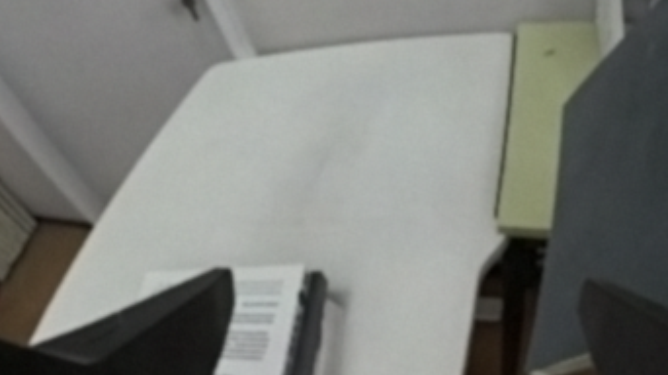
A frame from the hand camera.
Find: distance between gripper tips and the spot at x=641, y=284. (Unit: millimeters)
117 mm

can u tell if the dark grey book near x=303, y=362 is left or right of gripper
left

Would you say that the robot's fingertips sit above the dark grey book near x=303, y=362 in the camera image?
yes

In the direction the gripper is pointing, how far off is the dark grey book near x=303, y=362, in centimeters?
19.8 cm

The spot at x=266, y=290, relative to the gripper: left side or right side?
left

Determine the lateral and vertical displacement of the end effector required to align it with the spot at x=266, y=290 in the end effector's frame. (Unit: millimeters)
left: 102 mm, then down: 142 mm

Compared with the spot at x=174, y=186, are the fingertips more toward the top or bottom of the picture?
bottom

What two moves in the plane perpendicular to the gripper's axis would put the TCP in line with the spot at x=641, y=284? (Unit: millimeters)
right: 100 mm, then down: 27 mm

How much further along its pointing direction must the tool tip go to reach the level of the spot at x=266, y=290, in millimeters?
251 mm

